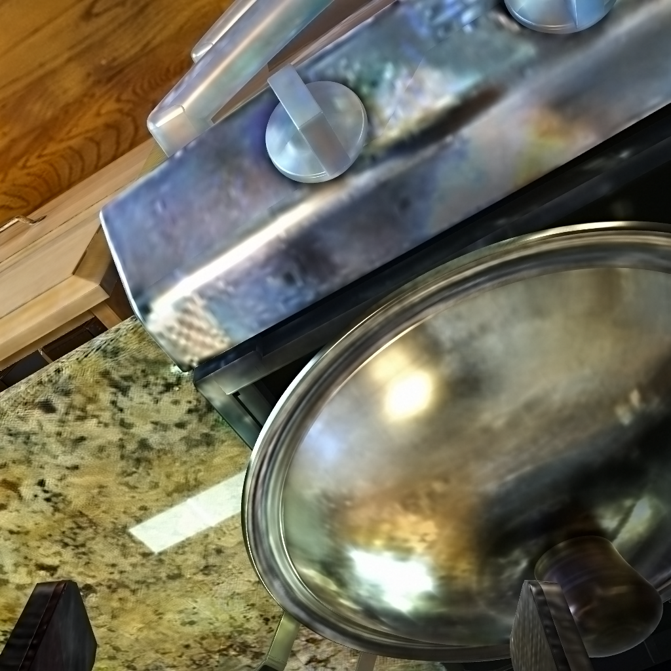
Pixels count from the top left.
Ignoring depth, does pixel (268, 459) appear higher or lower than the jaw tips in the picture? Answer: Pixel (268, 459) is higher in the picture.
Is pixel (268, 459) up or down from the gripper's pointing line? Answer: For pointing at pixel (268, 459), the required vertical shift in the gripper frame is down.
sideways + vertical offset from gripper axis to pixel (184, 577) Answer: Move 104 mm to the left and 262 mm down.
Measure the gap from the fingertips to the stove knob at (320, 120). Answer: Around 188 mm, I'd say.
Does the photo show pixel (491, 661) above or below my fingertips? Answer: In the photo, pixel (491, 661) is below the fingertips.
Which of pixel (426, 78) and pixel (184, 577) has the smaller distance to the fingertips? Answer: It's pixel (426, 78) that's closer.
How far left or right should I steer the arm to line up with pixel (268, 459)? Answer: Approximately 21 mm to the left.
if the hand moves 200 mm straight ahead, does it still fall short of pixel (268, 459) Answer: No.
